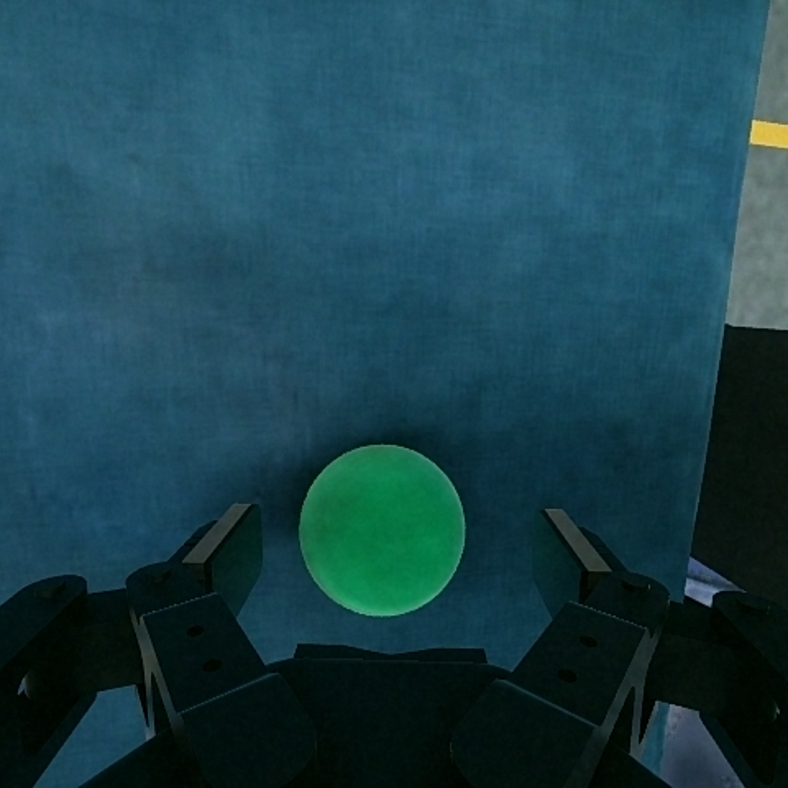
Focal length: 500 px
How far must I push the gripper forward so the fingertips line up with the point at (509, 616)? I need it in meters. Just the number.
0.048
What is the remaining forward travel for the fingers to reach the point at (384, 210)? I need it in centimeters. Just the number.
3.0
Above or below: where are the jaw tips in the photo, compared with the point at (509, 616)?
above
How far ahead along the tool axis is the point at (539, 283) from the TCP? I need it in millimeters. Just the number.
45
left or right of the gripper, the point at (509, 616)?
right
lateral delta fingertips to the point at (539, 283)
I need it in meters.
0.050 to the right
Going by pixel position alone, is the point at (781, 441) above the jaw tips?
yes
